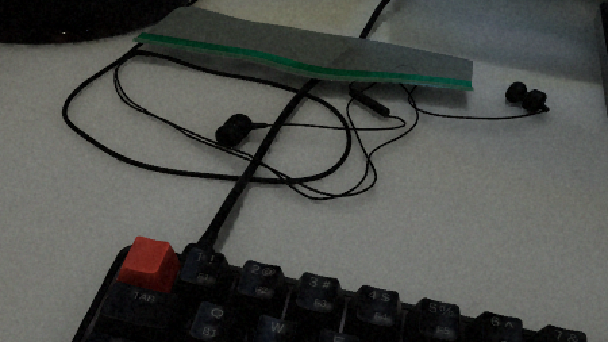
Prompt: From the camera's point of view, which is nearer: the translucent plastic bag at <262, 46> or the black keyboard cable at <208, 239>? Reply in plain English.
Response: Closer: the black keyboard cable

Prompt: The black wired accessory at <520, 92> — depth? Reply in plain English.
Response: Around 417 millimeters.

Prompt: What's the distance to the spot at <8, 261> from the camera position? Reply in plain English.
Response: Estimated at 275 millimeters.

Prompt: Which is closer: the spot at <523, 133>, the spot at <546, 279>? Reply in plain English.
Response: That's the spot at <546, 279>.

Prompt: Is the spot at <118, 88> at a shallower depth than the spot at <216, 195>?
Response: nope

Prompt: How far away does the spot at <507, 143> sit from the point where this was shot? Reply in plain English.
Response: Depth: 387 millimeters.

